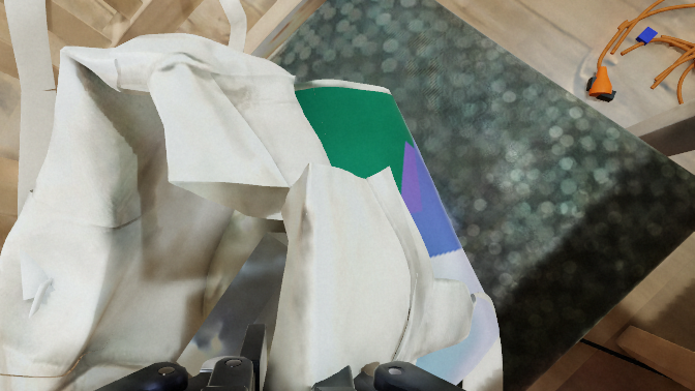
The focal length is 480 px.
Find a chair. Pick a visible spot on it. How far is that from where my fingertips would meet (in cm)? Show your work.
Where the fingertips would meet: pixel (286, 349), depth: about 18.9 cm
Chair: pixel (633, 343), depth: about 77.0 cm
Ahead = object depth - fingertip depth = 77.0 - 18.9 = 58.1 cm
Right of the fingertips: about 54.0 cm
Down from the fingertips: about 19.3 cm
Total distance = sqrt(ahead^2 + right^2 + down^2) = sqrt(58.1^2 + 54.0^2 + 19.3^2) = 81.6 cm
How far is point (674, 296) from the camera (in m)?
0.809
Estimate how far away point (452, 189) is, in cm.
45.5
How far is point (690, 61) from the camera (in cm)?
83.3
